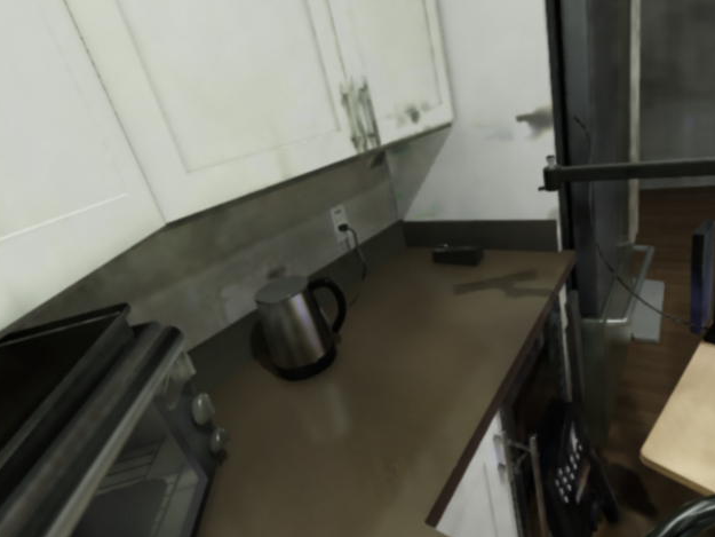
### Let me know the depth of the electric kettle at (306, 340). Answer in cm.
87.1 cm

### Pick the farther one: the dark rectangular block at (449, 258) or the spot at pixel (199, 139).
the dark rectangular block at (449, 258)

### Report the depth value at the spot at pixel (21, 440). Answer in cm.
39.0 cm

### Give me the depth of the spot at pixel (46, 457). Answer in cm.
41.3 cm

